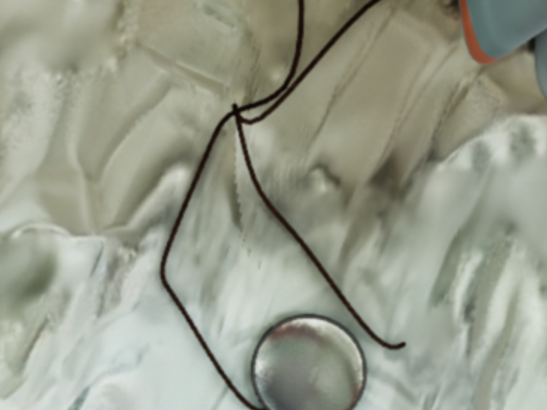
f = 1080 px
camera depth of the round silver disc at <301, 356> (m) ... 0.91
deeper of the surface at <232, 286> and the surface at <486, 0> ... surface at <232, 286>
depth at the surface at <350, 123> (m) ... 0.89
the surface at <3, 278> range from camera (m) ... 0.93
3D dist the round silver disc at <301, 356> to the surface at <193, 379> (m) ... 0.10
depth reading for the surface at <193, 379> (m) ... 0.94
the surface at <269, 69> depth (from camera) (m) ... 0.86
